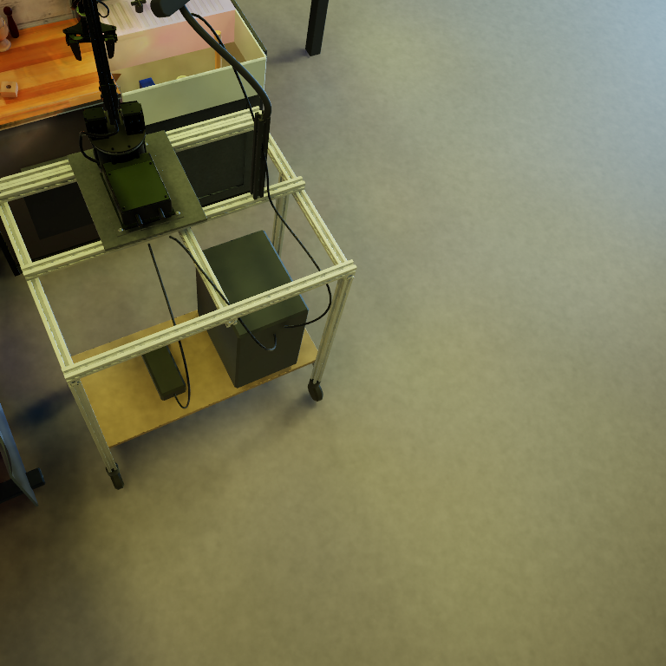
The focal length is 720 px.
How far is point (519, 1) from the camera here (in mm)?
2702

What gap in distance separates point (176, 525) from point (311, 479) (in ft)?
1.093

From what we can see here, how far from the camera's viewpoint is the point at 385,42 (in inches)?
98.20

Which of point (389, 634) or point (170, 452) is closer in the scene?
point (389, 634)

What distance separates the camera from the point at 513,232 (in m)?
2.184

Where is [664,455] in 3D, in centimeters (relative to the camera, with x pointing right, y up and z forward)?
(88.3, -32.7, 190.7)

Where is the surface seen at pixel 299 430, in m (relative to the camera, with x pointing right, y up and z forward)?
(-0.084, -0.244, 1.795)

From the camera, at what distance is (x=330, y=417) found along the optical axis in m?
1.822

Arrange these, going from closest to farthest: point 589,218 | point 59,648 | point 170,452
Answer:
point 59,648
point 170,452
point 589,218

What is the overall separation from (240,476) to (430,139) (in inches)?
49.51

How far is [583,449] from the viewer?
1882 millimetres

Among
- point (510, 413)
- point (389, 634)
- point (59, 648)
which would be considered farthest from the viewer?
point (510, 413)

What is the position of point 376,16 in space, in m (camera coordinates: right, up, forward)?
(0.156, 1.124, 2.548)

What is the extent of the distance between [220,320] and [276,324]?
21.9cm

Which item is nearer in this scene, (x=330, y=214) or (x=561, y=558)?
(x=561, y=558)

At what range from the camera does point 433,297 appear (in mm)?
2034

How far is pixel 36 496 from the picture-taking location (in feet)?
5.356

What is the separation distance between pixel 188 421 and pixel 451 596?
0.750m

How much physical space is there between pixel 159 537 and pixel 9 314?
2.285 ft

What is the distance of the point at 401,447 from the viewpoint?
1.813 m

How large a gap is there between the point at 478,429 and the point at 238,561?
69.1 centimetres

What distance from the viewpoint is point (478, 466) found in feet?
5.966

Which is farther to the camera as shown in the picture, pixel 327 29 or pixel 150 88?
pixel 327 29
